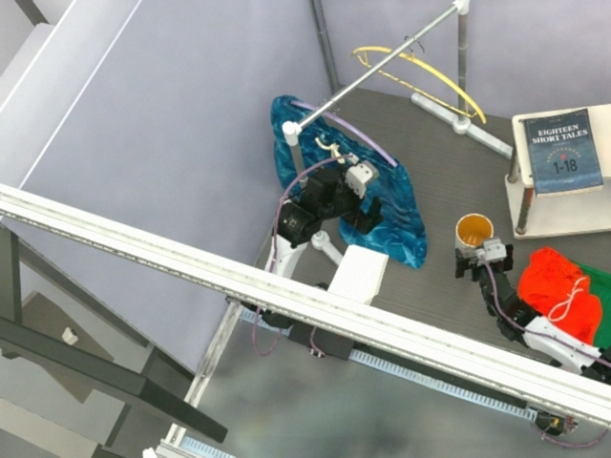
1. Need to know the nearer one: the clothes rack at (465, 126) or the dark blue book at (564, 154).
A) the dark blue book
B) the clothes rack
A
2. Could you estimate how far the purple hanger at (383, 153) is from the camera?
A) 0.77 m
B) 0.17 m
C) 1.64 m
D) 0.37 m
C
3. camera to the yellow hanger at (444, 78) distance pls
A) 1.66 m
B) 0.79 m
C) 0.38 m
A
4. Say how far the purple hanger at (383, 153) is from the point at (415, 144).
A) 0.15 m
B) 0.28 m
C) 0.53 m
C
